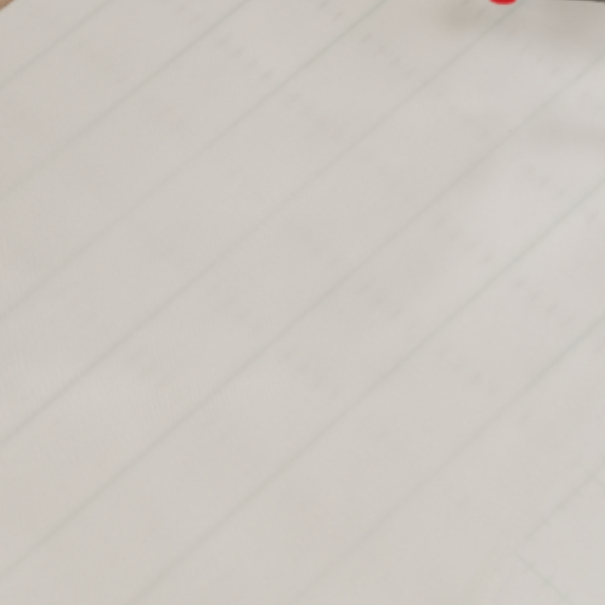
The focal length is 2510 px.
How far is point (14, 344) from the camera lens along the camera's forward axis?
3.747ft

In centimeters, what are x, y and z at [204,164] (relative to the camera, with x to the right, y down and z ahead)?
(-4.6, -6.5, 118.5)

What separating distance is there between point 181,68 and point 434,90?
4.84 inches

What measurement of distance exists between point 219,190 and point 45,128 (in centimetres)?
9.3

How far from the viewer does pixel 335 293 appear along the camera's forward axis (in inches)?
45.05

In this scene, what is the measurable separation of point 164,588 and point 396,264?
0.613ft

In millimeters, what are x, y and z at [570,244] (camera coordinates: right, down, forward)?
(123, -26, 1149)

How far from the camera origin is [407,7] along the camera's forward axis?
122.3 centimetres

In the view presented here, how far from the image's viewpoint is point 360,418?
3.645 feet

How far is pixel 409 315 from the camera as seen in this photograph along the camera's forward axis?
1136 mm

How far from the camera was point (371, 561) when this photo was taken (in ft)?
3.529

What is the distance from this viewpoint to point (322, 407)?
3.659 ft

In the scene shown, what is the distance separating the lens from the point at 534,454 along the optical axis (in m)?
1.096

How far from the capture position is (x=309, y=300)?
1.144m

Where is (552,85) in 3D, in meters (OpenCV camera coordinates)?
(0.119, -0.103, 1.194)

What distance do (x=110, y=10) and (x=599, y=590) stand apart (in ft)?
1.262
